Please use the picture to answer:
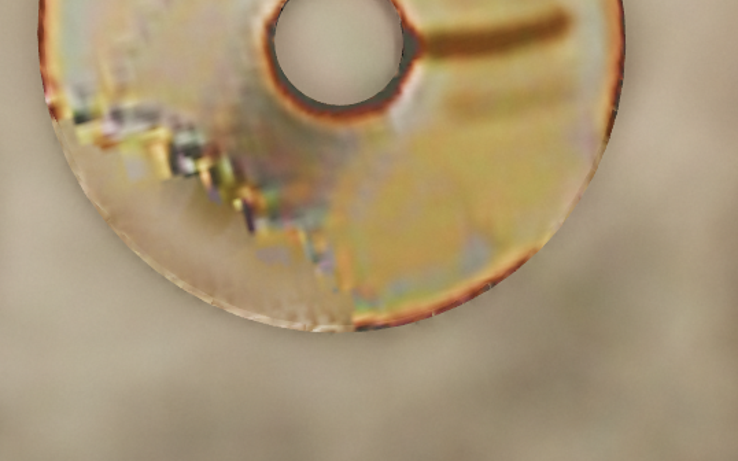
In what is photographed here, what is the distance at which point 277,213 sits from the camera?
0.425 ft

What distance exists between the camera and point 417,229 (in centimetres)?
13.1

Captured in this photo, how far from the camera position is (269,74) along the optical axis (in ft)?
0.424

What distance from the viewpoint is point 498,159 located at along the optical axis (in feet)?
0.429

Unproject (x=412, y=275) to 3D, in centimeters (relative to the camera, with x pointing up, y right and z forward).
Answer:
(-0.5, 0.5, 13.1)

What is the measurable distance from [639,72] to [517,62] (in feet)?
0.054

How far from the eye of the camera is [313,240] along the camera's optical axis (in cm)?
13.0

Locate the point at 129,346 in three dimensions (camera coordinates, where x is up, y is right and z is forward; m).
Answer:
(-0.014, -0.029, 0.132)

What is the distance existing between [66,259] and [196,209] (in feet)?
0.057

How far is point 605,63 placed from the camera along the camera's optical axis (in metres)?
0.131

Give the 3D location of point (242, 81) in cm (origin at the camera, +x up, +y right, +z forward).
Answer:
(1.8, -1.5, 12.9)

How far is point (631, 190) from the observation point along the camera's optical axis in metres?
0.134

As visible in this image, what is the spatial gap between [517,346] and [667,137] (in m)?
0.033

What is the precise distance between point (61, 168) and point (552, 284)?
0.062 meters

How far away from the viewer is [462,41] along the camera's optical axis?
0.130 metres

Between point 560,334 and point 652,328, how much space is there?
0.012 metres

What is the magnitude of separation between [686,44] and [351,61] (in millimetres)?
42

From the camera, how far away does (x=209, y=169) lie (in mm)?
129
